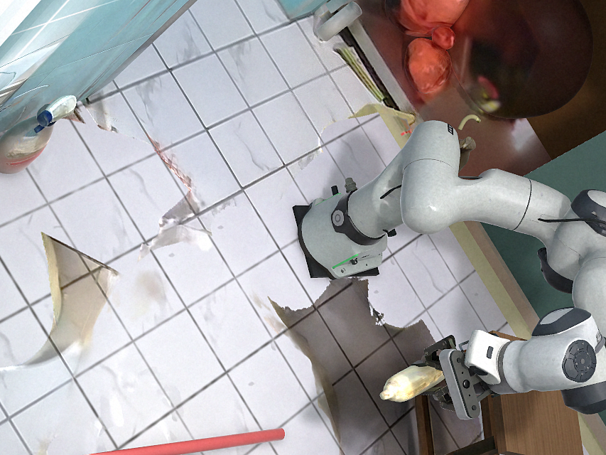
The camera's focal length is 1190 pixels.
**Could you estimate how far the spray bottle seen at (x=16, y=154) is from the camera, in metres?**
2.13

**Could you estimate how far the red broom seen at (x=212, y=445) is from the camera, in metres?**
2.20

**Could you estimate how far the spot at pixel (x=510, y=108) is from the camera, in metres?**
2.90

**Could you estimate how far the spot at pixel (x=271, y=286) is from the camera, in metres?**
2.49

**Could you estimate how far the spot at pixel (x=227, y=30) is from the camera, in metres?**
2.70

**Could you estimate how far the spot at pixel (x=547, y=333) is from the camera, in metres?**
1.95

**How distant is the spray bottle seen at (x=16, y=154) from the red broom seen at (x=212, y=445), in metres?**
0.64

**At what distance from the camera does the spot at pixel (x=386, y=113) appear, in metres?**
2.91

